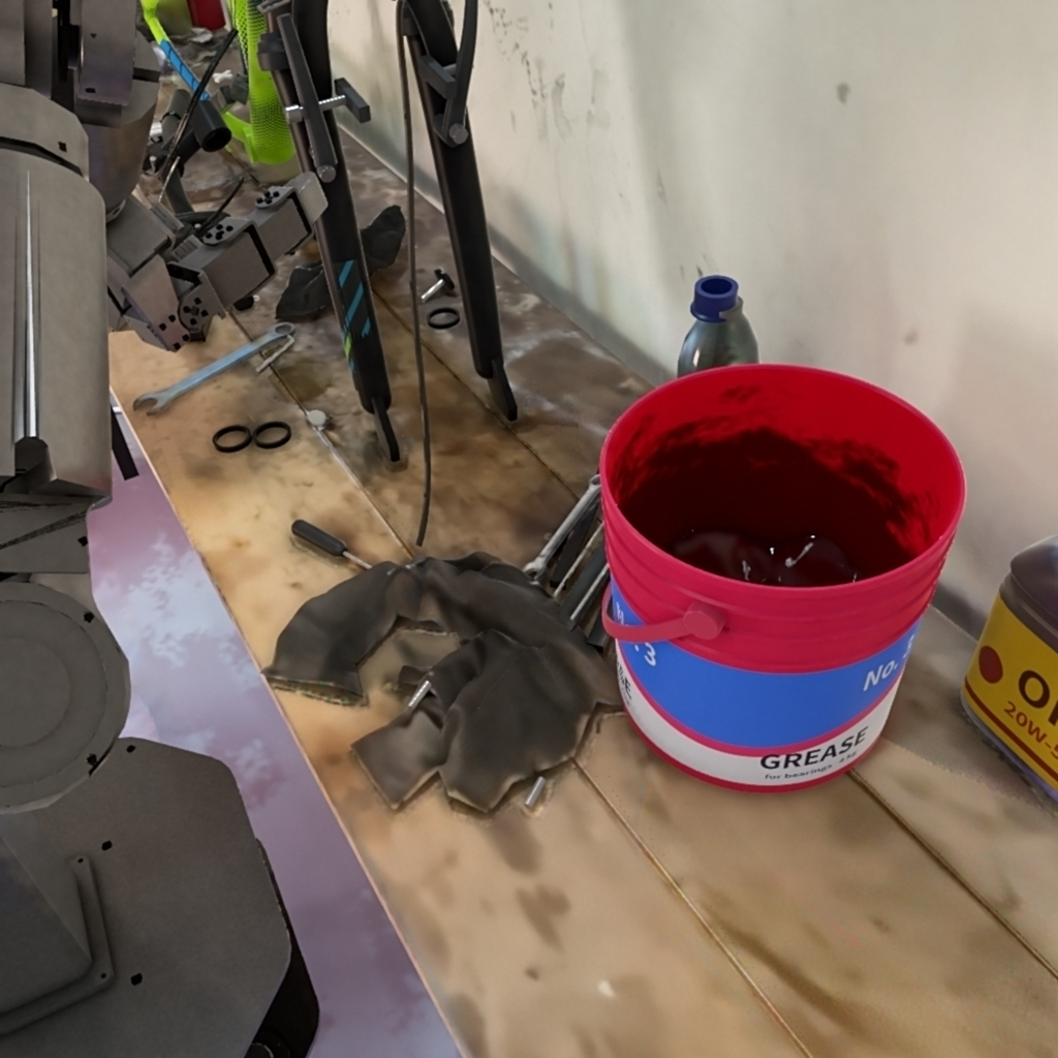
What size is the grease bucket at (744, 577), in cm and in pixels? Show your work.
True span ≈ 26.6 cm
Edges: (677, 768), (823, 370)
Apparent span = sqrt((823 - 677)^2 + (768 - 370)^2) = 424 px
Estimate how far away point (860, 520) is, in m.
0.708
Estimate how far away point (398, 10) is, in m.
0.687
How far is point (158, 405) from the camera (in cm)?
100.7
